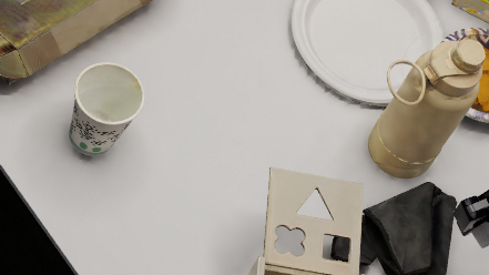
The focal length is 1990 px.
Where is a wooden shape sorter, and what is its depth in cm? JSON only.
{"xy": [278, 212], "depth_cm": 244.5}
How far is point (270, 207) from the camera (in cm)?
244.4
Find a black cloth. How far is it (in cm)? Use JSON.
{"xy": [419, 231], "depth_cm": 259.6}
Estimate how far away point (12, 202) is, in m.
3.309
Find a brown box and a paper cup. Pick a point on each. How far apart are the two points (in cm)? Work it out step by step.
Brown box: at (37, 31), depth ≈ 253.0 cm
Paper cup: at (102, 82), depth ≈ 252.4 cm
Gap in the image plane ≈ 10.6 cm
Depth gap = 253.0 - 252.4 = 0.6 cm
Total distance = √(gap in the image plane² + depth gap²) = √(10.6² + 0.6²) = 10.6 cm
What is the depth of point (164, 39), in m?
2.675
